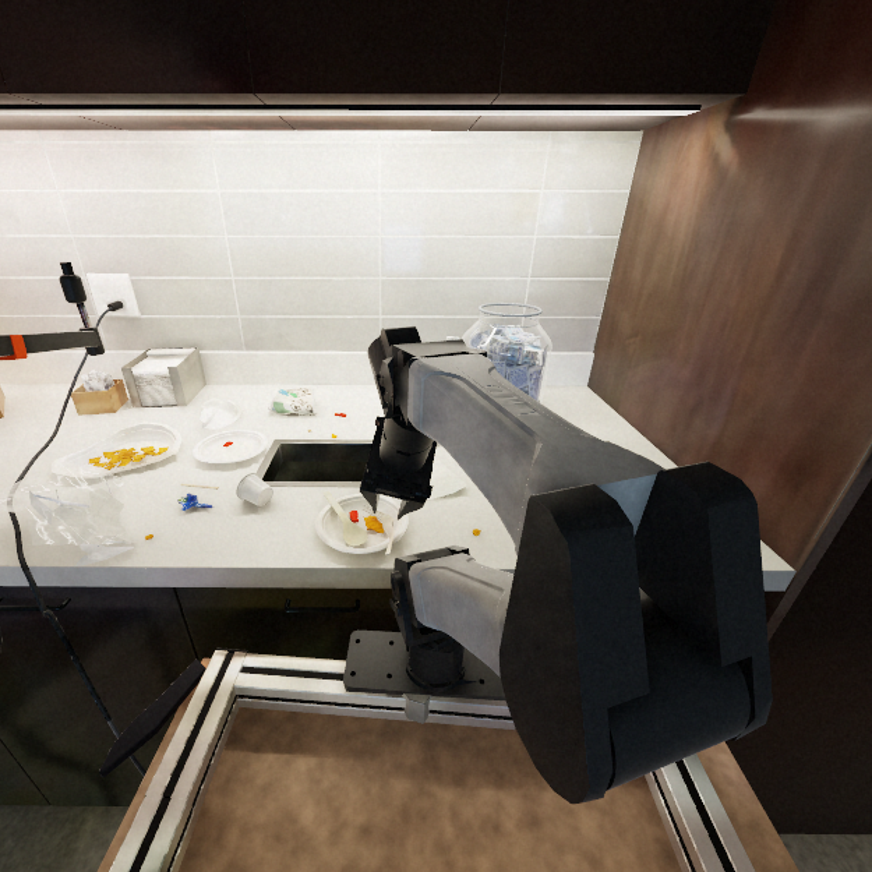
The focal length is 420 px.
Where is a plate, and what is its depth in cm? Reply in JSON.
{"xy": [219, 454], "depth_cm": 89.3}
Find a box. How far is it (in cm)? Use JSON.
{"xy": [94, 403], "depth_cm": 105.9}
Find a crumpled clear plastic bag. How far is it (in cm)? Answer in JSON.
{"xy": [76, 500], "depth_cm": 70.1}
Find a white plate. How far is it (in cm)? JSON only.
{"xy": [325, 532], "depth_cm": 65.7}
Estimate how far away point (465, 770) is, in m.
0.42
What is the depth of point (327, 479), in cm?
133.8
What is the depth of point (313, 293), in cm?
116.2
